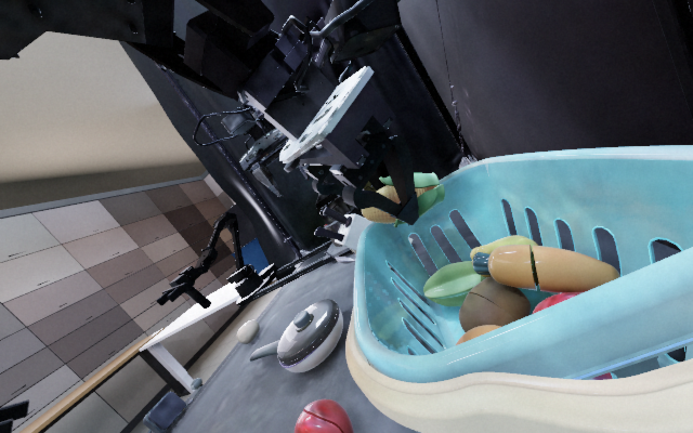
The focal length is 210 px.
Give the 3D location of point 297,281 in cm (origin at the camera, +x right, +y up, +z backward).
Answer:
(-16.9, -22.5, -72.2)

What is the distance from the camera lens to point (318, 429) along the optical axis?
0.17 meters

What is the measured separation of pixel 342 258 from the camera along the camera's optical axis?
0.41 metres

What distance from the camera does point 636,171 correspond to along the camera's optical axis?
10.9 cm

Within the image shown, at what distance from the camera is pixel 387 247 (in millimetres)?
286

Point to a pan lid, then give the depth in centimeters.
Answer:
(316, 315), 33.9 centimeters

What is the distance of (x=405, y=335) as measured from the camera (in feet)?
0.50

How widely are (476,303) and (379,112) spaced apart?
0.18m

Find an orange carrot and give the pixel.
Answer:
(528, 269)

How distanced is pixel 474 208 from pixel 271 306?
62.3 centimetres

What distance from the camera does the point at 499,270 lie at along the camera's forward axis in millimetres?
174

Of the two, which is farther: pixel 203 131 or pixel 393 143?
pixel 203 131

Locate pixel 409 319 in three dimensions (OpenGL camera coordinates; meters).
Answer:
(0.056, -0.091, -0.185)

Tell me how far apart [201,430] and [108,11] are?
0.51 m

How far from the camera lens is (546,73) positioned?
0.23 metres

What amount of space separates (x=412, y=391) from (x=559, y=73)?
0.33 metres

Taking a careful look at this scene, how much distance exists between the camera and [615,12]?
0.15 meters

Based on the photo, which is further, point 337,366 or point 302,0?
point 302,0

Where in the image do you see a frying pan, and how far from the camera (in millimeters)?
(322, 353), 291 millimeters

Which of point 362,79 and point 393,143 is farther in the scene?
point 393,143
